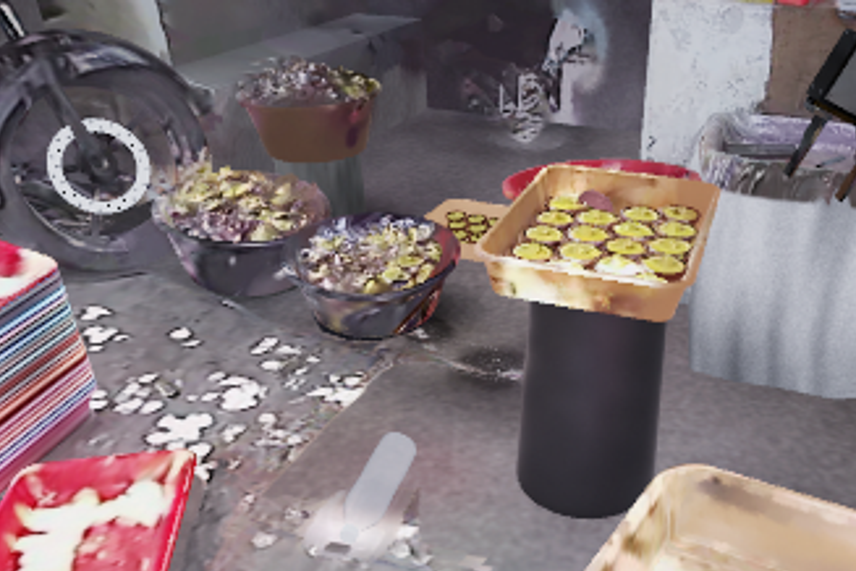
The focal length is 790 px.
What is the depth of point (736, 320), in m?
1.692
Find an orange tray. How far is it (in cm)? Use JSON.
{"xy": [574, 292], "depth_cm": 111.2}
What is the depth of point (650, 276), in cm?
114.0
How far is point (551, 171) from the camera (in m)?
1.429
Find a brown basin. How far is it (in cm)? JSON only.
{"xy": [312, 132], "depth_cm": 229.8}
